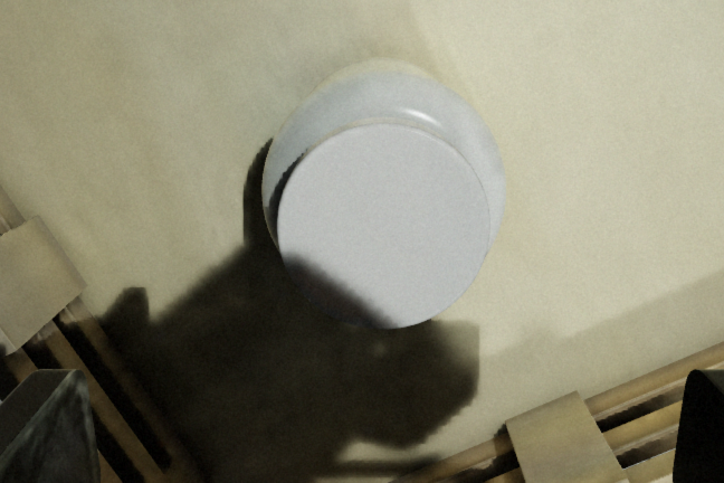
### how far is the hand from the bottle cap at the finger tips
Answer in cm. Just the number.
2.8

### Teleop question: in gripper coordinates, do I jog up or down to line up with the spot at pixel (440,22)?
up

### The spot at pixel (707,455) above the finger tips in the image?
No

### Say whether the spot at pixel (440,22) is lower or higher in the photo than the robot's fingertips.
Higher

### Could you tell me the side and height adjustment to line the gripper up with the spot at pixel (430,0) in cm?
right: 1.7, up: 6.5

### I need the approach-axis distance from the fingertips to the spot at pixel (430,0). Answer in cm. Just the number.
12.2

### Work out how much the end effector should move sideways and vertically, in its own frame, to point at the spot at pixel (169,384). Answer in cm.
left: 7.8, down: 7.2

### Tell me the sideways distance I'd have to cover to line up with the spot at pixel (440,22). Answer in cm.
right: 2.0

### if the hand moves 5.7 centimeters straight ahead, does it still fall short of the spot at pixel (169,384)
Yes

